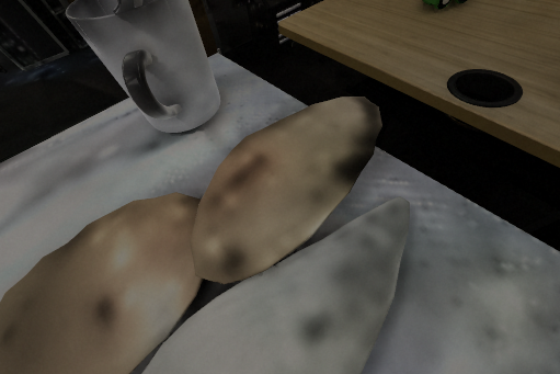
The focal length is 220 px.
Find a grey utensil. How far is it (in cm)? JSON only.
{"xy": [124, 3], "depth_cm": 11.4}
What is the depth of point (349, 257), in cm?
10.9
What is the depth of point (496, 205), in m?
1.145
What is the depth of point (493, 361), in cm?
9.2
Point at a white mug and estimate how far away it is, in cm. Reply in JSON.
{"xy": [152, 36], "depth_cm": 12.9}
